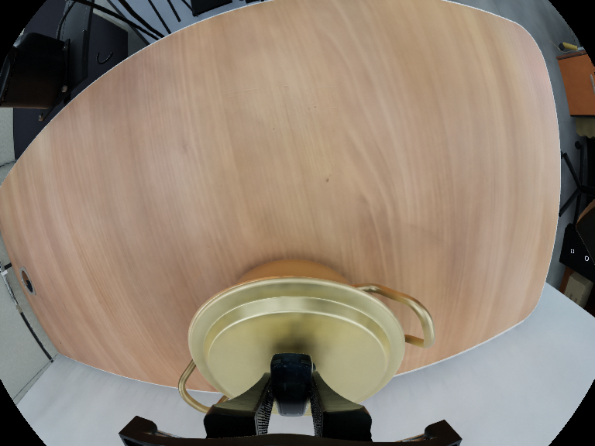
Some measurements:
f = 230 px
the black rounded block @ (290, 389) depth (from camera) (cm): 12
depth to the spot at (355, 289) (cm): 13
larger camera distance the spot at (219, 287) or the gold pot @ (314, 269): spot at (219, 287)
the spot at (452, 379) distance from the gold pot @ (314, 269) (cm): 27
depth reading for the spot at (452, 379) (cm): 21
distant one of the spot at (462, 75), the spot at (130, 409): spot at (130, 409)
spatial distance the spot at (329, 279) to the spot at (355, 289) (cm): 4
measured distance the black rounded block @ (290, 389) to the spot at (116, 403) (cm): 39
